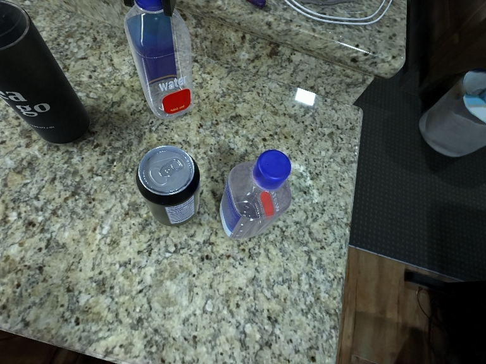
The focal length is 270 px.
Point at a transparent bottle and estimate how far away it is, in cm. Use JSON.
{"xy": [168, 52], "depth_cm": 27.8}
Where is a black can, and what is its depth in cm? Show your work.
Pixel: (166, 193)
Endpoints: (136, 186), (199, 186)
Size in pixels = 199 − 136 = 63 px
Actual size ≈ 6.3 cm
Distance from the camera = focal length × actual size / size in pixels = 270 × 6.3 / 63 = 27.0 cm
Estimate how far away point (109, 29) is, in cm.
48.2
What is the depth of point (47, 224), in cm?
34.5
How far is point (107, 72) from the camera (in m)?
0.447
